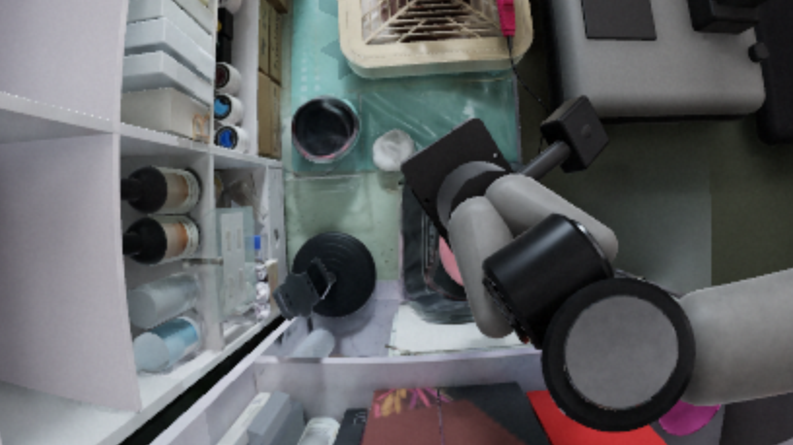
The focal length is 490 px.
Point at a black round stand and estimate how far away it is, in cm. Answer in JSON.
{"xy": [325, 263], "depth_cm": 60.6}
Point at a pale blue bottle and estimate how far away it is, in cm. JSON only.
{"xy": [168, 346], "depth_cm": 32.2}
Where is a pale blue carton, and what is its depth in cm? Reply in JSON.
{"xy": [135, 74], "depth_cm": 30.8}
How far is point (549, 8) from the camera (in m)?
0.929
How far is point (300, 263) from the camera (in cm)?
61.3
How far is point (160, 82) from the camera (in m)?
0.327
